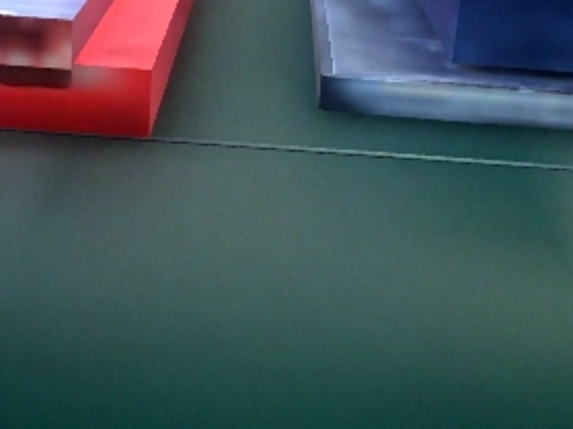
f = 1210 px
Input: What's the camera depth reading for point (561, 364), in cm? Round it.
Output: 29 cm
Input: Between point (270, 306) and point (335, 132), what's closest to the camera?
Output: point (270, 306)
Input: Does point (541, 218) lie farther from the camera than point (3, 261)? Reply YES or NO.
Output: YES
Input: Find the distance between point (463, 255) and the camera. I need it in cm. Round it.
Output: 35 cm
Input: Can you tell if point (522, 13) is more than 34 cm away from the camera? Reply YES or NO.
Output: YES
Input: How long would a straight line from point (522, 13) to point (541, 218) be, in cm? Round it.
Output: 15 cm
